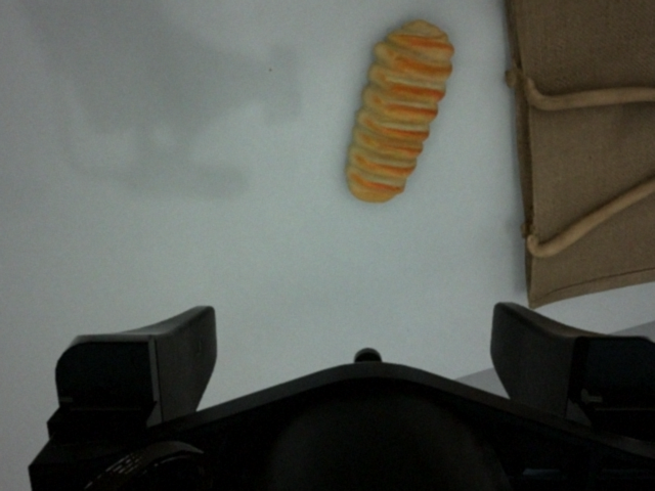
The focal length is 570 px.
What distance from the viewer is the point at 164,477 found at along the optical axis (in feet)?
0.400

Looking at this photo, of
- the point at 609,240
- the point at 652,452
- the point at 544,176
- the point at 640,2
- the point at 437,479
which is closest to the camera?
the point at 437,479

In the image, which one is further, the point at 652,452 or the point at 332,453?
the point at 652,452

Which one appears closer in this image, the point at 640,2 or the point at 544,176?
the point at 640,2

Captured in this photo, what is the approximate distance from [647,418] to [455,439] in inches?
2.32

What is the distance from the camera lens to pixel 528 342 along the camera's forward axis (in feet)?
0.563

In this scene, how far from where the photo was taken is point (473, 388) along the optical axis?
12.0 centimetres

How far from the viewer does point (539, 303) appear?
62.5 centimetres

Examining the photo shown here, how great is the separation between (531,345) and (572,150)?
413mm

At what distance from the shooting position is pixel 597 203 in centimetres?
55.5

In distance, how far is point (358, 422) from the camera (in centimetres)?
10.2

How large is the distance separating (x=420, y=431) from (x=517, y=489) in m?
0.039

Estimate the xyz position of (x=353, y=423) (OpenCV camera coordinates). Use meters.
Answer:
(0.005, 0.032, 0.102)

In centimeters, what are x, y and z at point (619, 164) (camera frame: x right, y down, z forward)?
(27.7, -7.7, 53.7)

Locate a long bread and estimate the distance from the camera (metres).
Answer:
(399, 63), 0.450 metres

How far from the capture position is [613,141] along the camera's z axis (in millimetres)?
526

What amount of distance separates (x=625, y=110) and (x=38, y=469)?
54.1cm

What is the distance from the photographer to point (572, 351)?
0.139 metres
